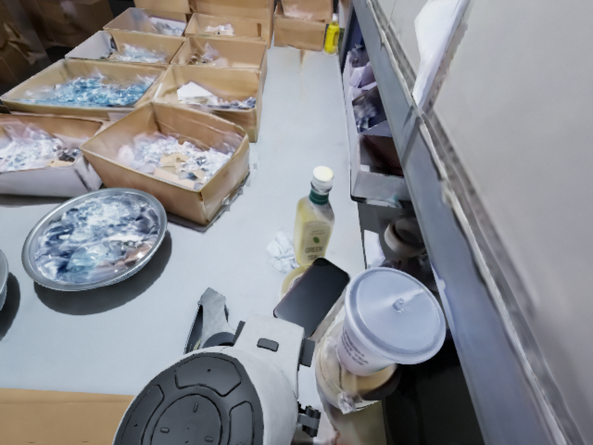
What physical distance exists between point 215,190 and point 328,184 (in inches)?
12.14

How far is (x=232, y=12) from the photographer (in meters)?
1.299

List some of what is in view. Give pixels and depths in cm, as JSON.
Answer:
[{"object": "brown cardboard box", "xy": [295, 33], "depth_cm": 140.4}, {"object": "black phone", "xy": [311, 298], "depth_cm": 52.9}]

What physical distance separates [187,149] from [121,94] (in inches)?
12.70

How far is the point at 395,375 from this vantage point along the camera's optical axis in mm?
393

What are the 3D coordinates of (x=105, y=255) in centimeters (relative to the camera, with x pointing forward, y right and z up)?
(55.3, -38.1, -6.5)

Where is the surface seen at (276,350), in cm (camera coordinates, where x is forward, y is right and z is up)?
(27.4, -2.0, -12.7)

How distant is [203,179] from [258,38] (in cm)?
76.7

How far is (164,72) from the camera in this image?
91.5 cm

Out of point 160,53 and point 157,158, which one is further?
point 160,53

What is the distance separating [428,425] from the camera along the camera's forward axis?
1.418 ft

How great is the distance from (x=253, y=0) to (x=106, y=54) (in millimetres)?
677

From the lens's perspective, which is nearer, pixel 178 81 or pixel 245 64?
pixel 178 81

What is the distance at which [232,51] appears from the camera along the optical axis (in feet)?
3.842

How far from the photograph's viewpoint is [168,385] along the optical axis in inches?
5.50

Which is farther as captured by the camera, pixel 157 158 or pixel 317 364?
pixel 157 158

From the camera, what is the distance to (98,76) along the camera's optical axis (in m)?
0.948

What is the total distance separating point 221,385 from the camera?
13.9cm
